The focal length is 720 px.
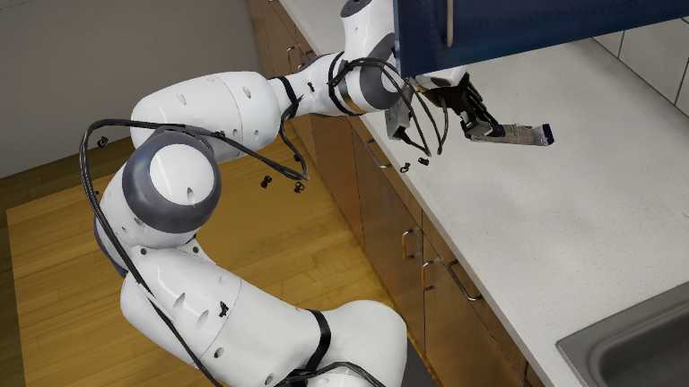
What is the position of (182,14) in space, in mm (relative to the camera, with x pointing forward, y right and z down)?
(2803, -628, -694)

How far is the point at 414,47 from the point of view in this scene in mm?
842

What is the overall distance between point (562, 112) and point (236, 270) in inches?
51.81

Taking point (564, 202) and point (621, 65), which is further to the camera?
point (621, 65)

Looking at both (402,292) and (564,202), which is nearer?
(564,202)

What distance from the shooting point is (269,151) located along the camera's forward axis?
2926mm

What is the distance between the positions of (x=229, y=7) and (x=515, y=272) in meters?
1.911

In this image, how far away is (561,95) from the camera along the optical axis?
1691 millimetres

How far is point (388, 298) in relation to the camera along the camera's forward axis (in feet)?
7.807

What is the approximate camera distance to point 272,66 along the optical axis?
9.312 feet

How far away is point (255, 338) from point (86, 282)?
1.952 meters

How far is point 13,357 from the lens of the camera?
235.7cm

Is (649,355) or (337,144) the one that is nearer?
(649,355)

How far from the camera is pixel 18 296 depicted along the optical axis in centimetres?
253.0

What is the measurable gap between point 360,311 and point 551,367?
486 millimetres

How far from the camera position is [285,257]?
8.333 feet

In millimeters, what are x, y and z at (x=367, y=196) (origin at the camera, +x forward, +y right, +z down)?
(2097, 66, 9)
